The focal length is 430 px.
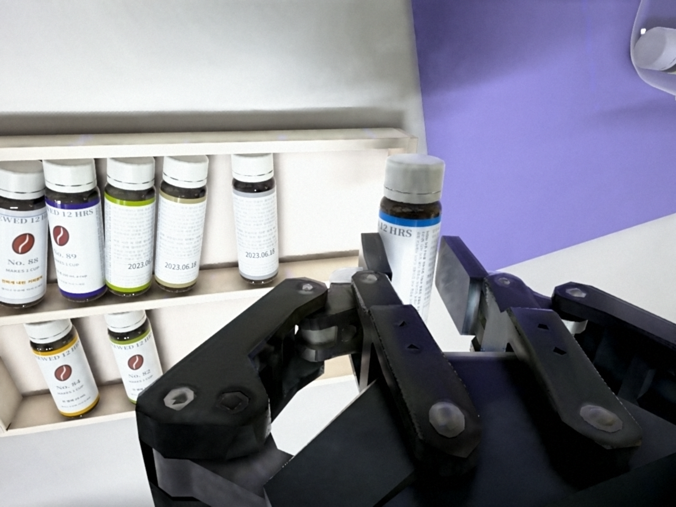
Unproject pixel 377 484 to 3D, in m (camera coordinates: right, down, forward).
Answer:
(0.006, 0.036, 0.068)

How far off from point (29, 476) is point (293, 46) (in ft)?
1.193

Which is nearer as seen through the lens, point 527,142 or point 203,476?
point 203,476

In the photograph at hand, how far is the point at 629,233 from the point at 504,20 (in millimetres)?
210

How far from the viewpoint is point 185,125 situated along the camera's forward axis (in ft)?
0.740

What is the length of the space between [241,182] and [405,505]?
0.187 metres

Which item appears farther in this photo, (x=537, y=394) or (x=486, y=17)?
(x=486, y=17)

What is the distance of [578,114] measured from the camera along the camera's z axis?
0.274 metres

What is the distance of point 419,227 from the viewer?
0.506 ft

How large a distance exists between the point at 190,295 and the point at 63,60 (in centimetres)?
13.0

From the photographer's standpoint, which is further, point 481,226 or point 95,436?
point 95,436

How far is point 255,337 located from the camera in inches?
3.78

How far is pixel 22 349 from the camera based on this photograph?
0.270 metres

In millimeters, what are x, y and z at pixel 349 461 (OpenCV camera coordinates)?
(2, 35, 72)

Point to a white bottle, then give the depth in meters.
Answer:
(81, 227), 0.215 meters

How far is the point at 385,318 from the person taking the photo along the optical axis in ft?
0.317

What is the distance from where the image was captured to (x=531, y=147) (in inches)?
10.97

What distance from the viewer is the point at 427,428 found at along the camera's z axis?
0.225 feet
